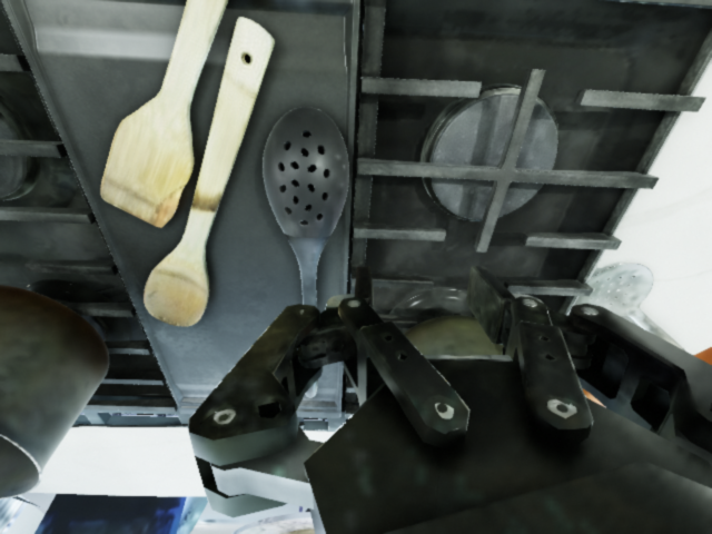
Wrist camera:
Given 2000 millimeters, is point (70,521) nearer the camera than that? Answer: yes
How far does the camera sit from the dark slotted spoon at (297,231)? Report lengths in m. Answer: about 0.264 meters
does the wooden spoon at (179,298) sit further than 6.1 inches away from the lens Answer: yes
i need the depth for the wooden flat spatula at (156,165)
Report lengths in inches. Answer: about 10.2 inches
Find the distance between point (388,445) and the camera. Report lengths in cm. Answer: about 6.9 centimeters
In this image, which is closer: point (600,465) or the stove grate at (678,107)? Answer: point (600,465)
